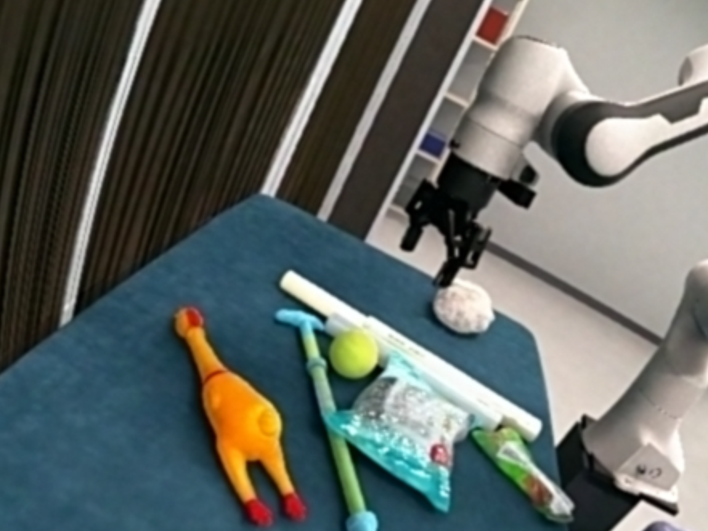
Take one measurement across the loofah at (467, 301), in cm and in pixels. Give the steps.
Physical size: about 9.5 cm
Edges: (451, 327), (478, 286)
Size in the image = sqrt((478 - 451)^2 + (327 - 286)^2) = 49 px
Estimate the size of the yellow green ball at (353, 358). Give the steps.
Physical size: about 6.6 cm
Edges: (353, 330), (353, 378)
Size in the image = 378 - 330 = 48 px
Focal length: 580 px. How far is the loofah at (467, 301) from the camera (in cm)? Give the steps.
Distance = focal length * physical size / size in the image = 580 * 9.5 / 49 = 112.4 cm
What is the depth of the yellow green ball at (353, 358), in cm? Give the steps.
Distance = focal length * physical size / size in the image = 580 * 6.6 / 48 = 79.8 cm
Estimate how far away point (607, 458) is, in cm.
88.0
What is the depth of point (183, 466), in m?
0.57
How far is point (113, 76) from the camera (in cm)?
76.2
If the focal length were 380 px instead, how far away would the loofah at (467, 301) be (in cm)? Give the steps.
Distance = focal length * physical size / size in the image = 380 * 9.5 / 49 = 73.7 cm
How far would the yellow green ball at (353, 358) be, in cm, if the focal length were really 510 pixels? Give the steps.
Distance = focal length * physical size / size in the image = 510 * 6.6 / 48 = 70.1 cm
